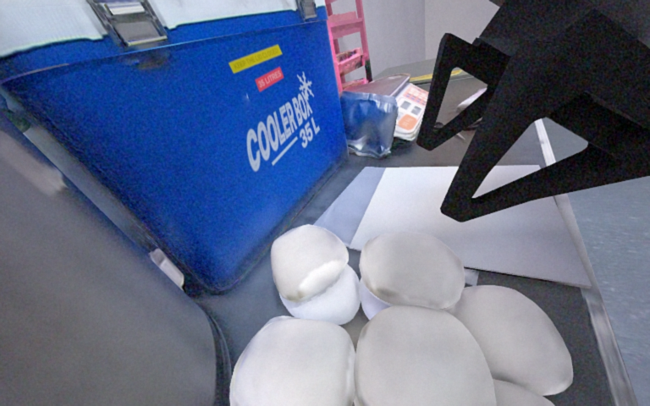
**Question:** What distance separates the wrapped rice packet near (301, 260) from the white wrapped rice cake near (437, 268), in cm? Leave out the unit.
**Answer:** 13.8

**Question:** Say the depth of the white wrapped rice cake near (437, 268). (Unit: cm) Leave out the unit.
**Answer:** 20.9

**Question:** Straight-line distance, pixel (515, 258) to pixel (122, 166), in cm? Leave out the unit.
**Answer:** 43.6

**Question:** Does the wrapped rice packet near (301, 260) sit beyond the 20 cm mark from the camera? Yes or no?
**Answer:** yes

**Question:** Could you estimate how far pixel (121, 74) is from the camera, in cm? Leave out the unit.
**Answer:** 21.2

**Question:** What's the camera depth reading for pixel (476, 94), in cm? Leave out the unit.
**Answer:** 71.5

**Question:** Estimate the distance from the camera to pixel (83, 317). (Unit: cm) Leave out the unit.
**Answer:** 13.0

